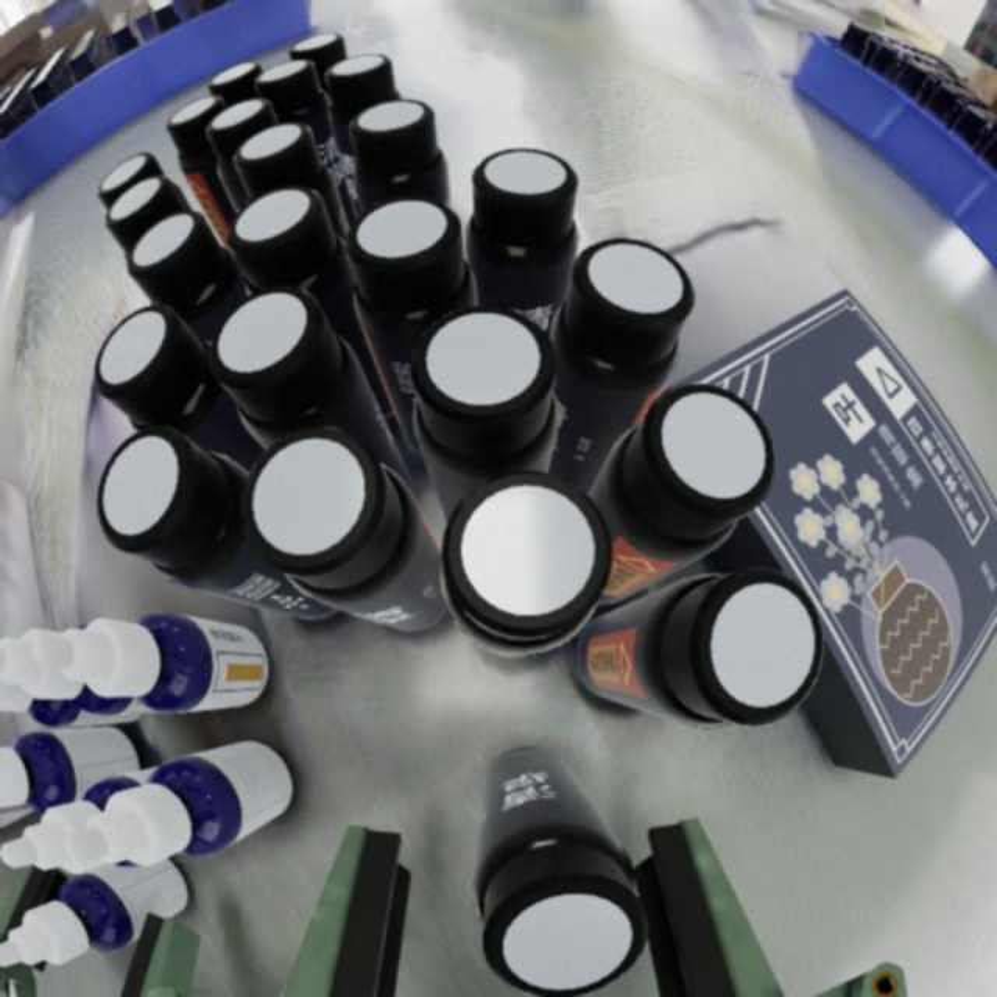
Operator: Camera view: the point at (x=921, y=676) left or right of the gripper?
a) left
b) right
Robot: b
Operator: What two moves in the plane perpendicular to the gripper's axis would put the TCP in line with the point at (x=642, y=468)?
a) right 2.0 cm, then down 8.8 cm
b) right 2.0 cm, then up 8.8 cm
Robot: b
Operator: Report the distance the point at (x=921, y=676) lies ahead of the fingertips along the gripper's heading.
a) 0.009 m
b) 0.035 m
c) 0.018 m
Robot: b
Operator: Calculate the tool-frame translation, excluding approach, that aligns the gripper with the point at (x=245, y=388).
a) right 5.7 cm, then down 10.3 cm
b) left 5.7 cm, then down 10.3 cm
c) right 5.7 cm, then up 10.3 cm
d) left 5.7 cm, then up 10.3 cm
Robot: d
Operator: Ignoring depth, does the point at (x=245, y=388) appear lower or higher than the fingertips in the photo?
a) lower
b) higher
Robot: b
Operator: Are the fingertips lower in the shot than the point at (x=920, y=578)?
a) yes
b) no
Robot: a
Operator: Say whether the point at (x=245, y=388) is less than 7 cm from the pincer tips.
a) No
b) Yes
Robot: a
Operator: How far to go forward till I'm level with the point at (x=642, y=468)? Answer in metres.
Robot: 0.014 m
